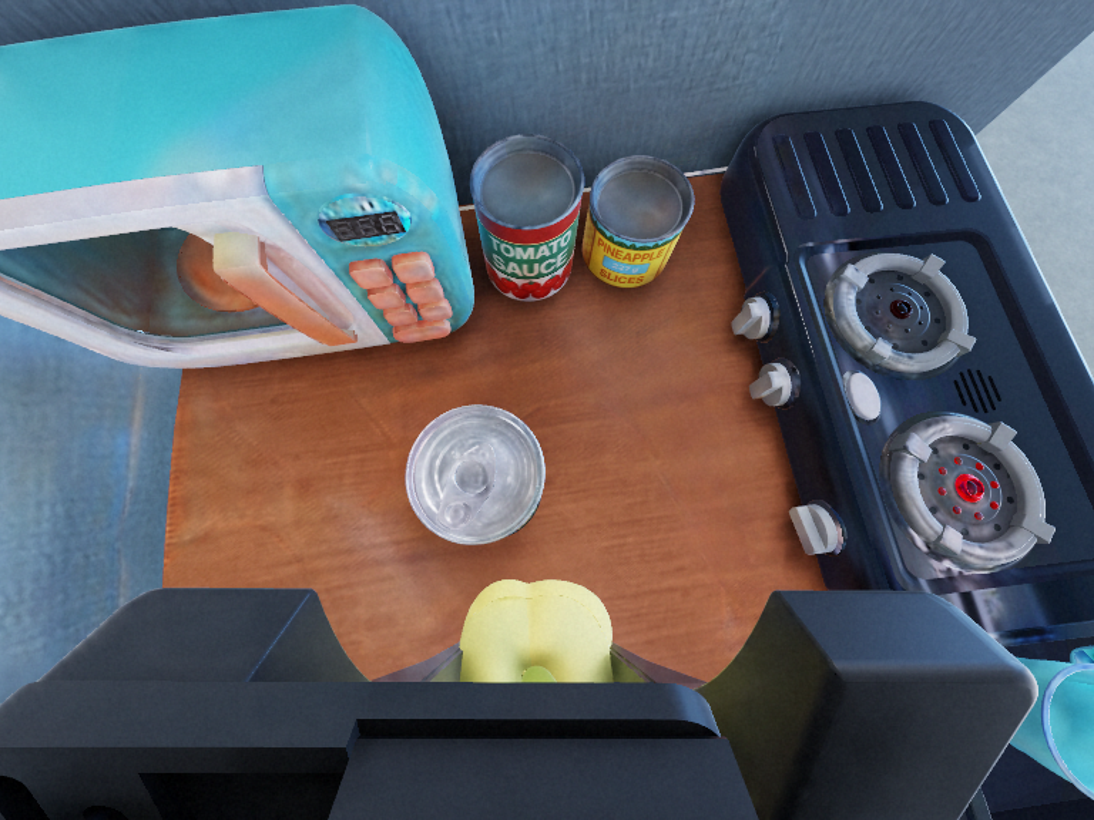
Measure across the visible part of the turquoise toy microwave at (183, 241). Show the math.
Real size: about 17.9 cm
Edge pixels: (156, 24), (199, 367)
Size in pixels = sqrt((199 - 156)^2 + (367 - 24)^2) = 346 px
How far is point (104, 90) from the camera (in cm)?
17.9
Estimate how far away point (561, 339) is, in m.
0.317
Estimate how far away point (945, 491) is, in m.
0.244
